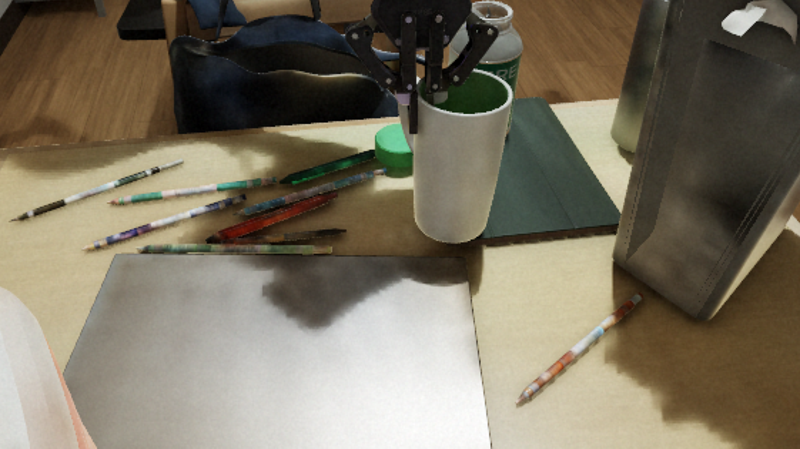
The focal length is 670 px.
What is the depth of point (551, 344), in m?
0.598
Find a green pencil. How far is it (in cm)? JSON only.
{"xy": [261, 248], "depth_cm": 68.6}
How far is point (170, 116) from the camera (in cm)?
230.3
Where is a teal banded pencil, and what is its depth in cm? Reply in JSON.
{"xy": [191, 190], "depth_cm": 76.1}
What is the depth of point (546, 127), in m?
0.836
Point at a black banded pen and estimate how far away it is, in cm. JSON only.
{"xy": [99, 188], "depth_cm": 76.7}
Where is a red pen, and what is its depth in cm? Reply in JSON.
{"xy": [307, 205], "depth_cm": 73.4}
